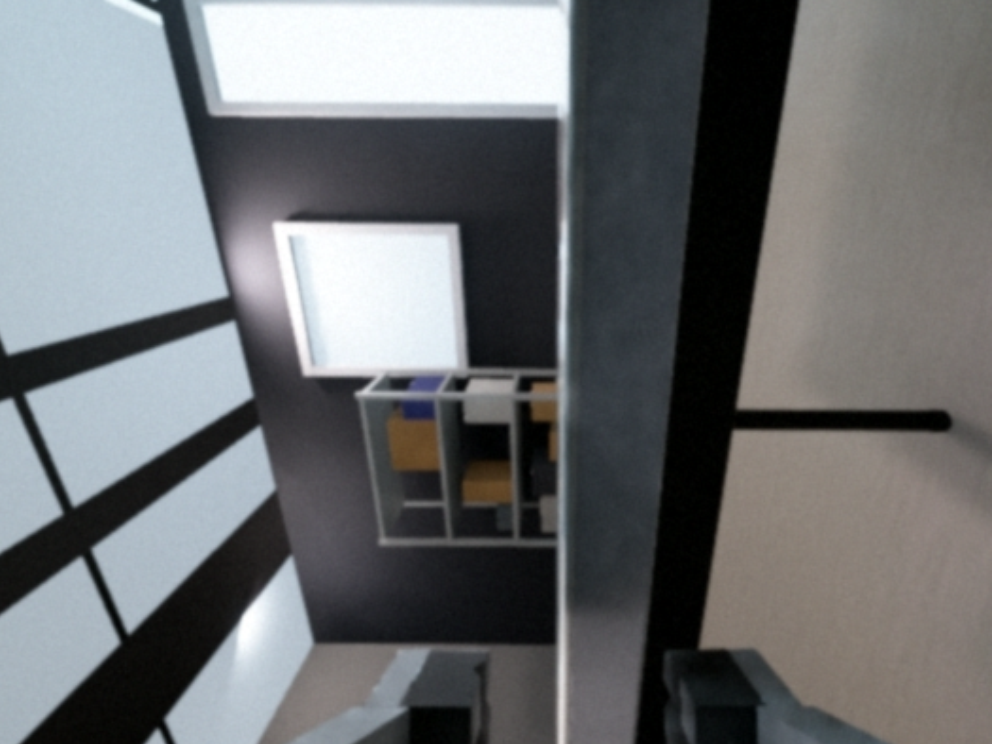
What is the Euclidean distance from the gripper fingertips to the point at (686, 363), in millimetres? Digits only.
109
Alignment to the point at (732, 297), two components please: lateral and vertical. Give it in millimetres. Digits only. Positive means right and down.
(+55, -85)
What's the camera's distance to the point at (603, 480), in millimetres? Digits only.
121
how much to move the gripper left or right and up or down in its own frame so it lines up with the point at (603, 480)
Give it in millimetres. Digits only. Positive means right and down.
(+9, -29)
